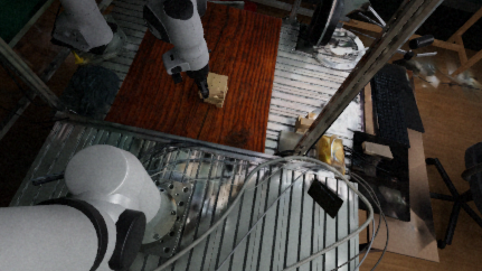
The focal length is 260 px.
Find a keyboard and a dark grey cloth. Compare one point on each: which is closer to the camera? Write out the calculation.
Keyboard: pixel (384, 84), depth ≈ 124.4 cm
Dark grey cloth: pixel (88, 87), depth ≈ 99.0 cm
Comparison: 99.0 < 124.4
Answer: dark grey cloth
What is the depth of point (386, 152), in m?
1.034
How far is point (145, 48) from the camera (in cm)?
114.7
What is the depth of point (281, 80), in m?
1.173
